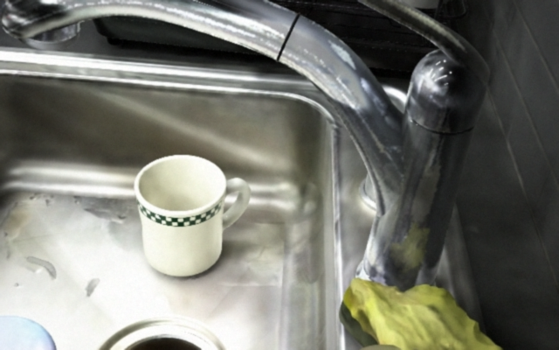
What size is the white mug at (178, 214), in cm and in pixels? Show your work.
Physical span ≈ 11.1 cm
Opposite edges: (151, 265), (208, 161)
Span in the image = √((208 − 151)² + (265 − 161)²) = 119 px
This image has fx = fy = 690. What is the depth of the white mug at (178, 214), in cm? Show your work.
Depth = focal length × physical span ÷ span in the image = 690 × 11.1 ÷ 119 = 64.4 cm
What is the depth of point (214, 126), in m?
0.699
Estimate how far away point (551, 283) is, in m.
0.503
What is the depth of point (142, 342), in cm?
60.5
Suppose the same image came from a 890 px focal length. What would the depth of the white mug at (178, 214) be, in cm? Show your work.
Depth = focal length × physical span ÷ span in the image = 890 × 11.1 ÷ 119 = 83.0 cm
